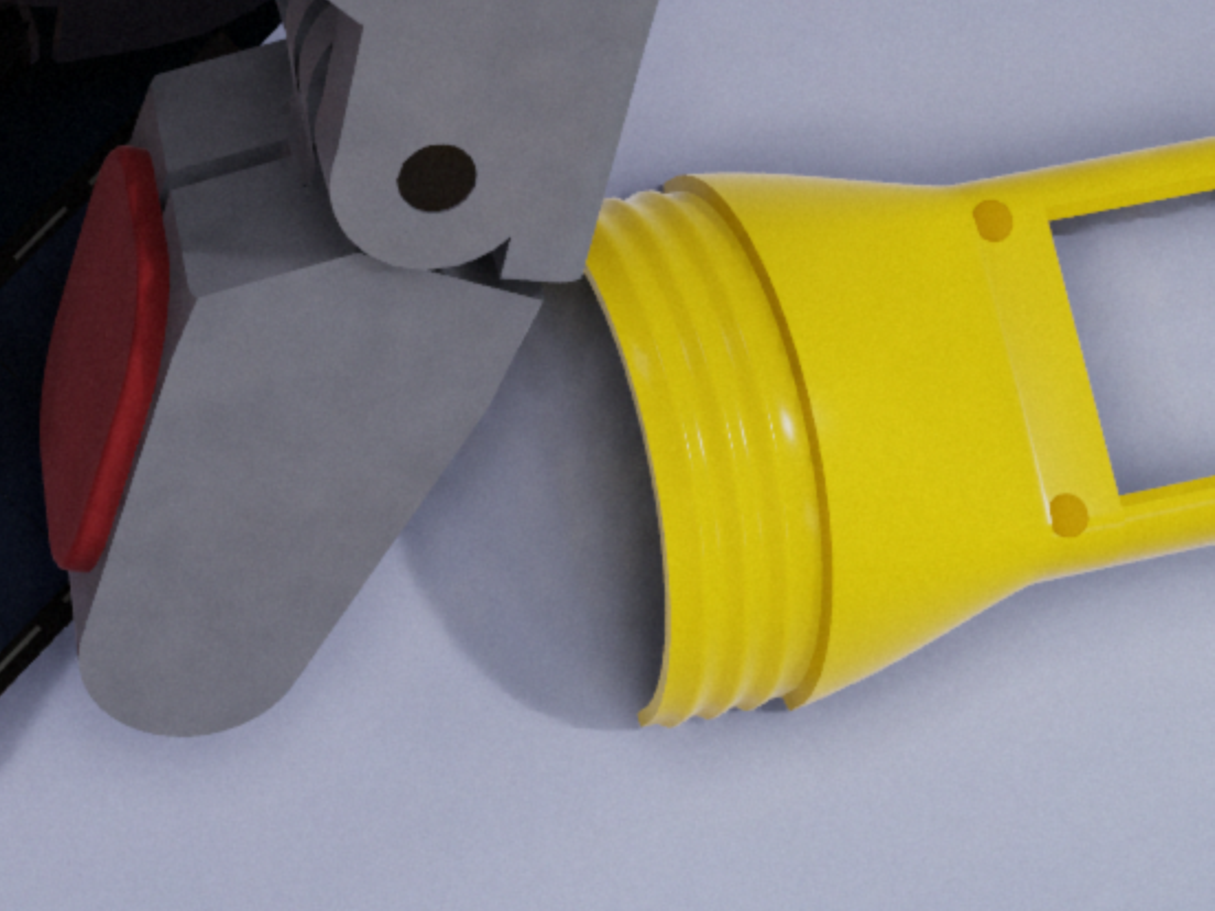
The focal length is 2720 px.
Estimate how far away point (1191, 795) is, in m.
0.272
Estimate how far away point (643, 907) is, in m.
0.262
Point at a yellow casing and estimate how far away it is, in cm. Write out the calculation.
Position in the image: (806, 505)
Edge pixels: (896, 182), (950, 628)
Span in the image = √((950 - 896)² + (628 - 182)²) = 449 px
Physical span ≈ 4.3 cm
Depth = focal length × physical span / span in the image = 2720 × 4.3 / 449 = 26.0 cm
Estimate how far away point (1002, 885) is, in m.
0.267
